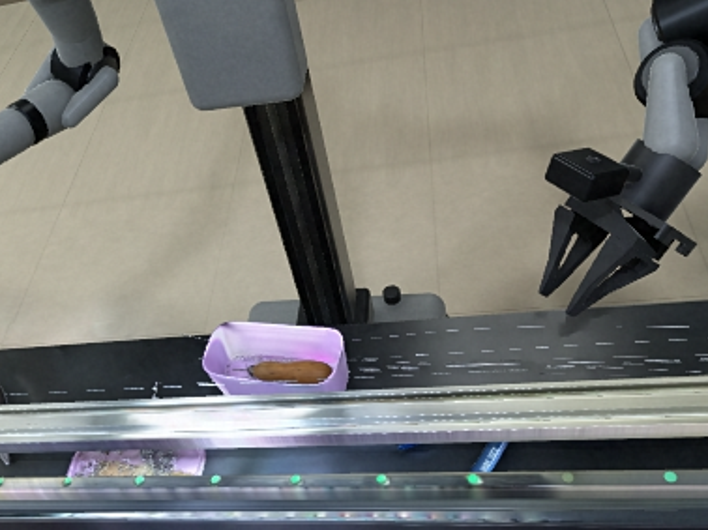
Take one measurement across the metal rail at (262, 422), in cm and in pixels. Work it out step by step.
Physical size: about 4.5 cm
Edges: (261, 395), (264, 447)
Apparent size = sqrt((264 - 261)^2 + (447 - 395)^2) = 52 px
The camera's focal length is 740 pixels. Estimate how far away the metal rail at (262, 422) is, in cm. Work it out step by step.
Distance = focal length * physical size / apparent size = 740 * 4.5 / 52 = 64.0 cm
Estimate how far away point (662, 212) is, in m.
0.587
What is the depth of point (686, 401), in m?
0.546
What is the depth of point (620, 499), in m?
0.486
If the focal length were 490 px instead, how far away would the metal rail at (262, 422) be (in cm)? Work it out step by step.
Distance = focal length * physical size / apparent size = 490 * 4.5 / 52 = 42.4 cm
